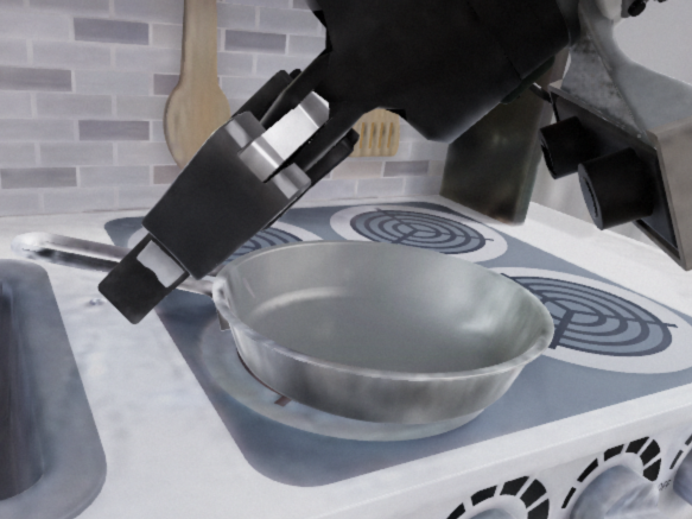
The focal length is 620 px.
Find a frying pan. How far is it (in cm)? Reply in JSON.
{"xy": [344, 297], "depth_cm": 28.6}
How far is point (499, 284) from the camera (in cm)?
25.6
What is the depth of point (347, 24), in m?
0.17
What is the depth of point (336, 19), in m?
0.17
